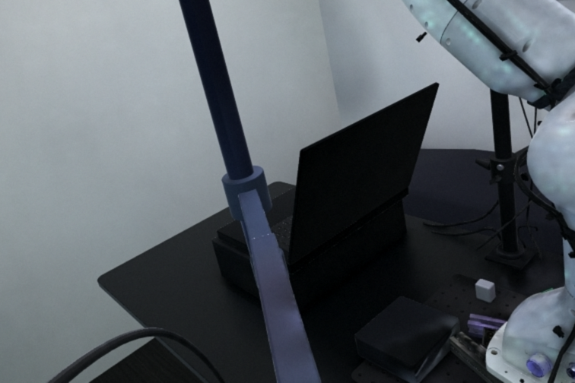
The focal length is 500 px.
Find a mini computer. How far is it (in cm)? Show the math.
Pixel: (414, 345)
Opposite edges: (374, 318), (444, 356)
Span in the image = sqrt((444 - 374)^2 + (356 - 318)^2) = 80 px
Real span: about 11.6 cm
Distance from the camera = focal length * real span / span in the image = 500 * 11.6 / 80 = 72.5 cm
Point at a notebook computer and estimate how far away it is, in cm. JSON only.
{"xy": [332, 195], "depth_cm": 85.4}
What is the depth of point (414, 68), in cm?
223.2
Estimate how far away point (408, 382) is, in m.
0.710
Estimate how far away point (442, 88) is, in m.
2.167
